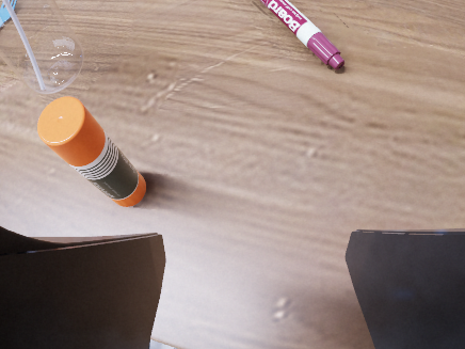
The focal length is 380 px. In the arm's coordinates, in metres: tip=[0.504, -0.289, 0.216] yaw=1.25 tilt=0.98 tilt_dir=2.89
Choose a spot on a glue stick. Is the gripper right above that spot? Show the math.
Glue stick: at (121, 170)
Going straight down, the gripper lands at: (261, 279)
Error right in the image ≈ -0.080 m
Error up in the image ≈ 0.058 m
Image right, in the arm's axes = (cos(yaw), sin(yaw)) = (cos(1.25), sin(1.25)) = (0.315, 0.949)
Image up, in the arm's axes = (-sin(yaw), cos(yaw)) = (-0.949, 0.315)
Move = error right × image right + error up × image up = -0.080 × (0.315, 0.949) + 0.058 × (-0.949, 0.315) = (-0.080, -0.058) m
Target = tip + move = (0.504, -0.289) + (-0.080, -0.058) = (0.424, -0.347) m
Distance to move = √((-0.080)² + (-0.058)²) = 0.099 m
Lined up (within 0.02 m)? 0.099 ≥ 0.02, so no
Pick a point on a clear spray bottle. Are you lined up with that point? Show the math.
Clear spray bottle: at (20, 35)
Going straight down, the gripper lands at: (261, 279)
Error right in the image ≈ -0.159 m
Error up in the image ≈ 0.143 m
Image right, in the arm's axes = (cos(yaw), sin(yaw)) = (cos(1.25), sin(1.25)) = (0.315, 0.949)
Image up, in the arm's axes = (-sin(yaw), cos(yaw)) = (-0.949, 0.315)
Move = error right × image right + error up × image up = -0.159 × (0.315, 0.949) + 0.143 × (-0.949, 0.315) = (-0.186, -0.106) m
Target = tip + move = (0.504, -0.289) + (-0.186, -0.106) = (0.318, -0.395) m
Distance to move = √((-0.186)² + (-0.106)²) = 0.214 m
Lined up (within 0.02 m)? 0.214 ≥ 0.02, so no
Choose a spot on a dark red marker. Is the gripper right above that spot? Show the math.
Dark red marker: at (279, 11)
Going straight down, the gripper lands at: (261, 279)
Error right in the image ≈ 0.022 m
Error up in the image ≈ 0.207 m
Image right, in the arm's axes = (cos(yaw), sin(yaw)) = (cos(1.25), sin(1.25)) = (0.315, 0.949)
Image up, in the arm's axes = (-sin(yaw), cos(yaw)) = (-0.949, 0.315)
Move = error right × image right + error up × image up = 0.022 × (0.315, 0.949) + 0.207 × (-0.949, 0.315) = (-0.190, 0.086) m
Target = tip + move = (0.504, -0.289) + (-0.190, 0.086) = (0.314, -0.203) m
Distance to move = √((-0.190)² + 0.086²) = 0.209 m
Lined up (within 0.02 m)? 0.209 ≥ 0.02, so no
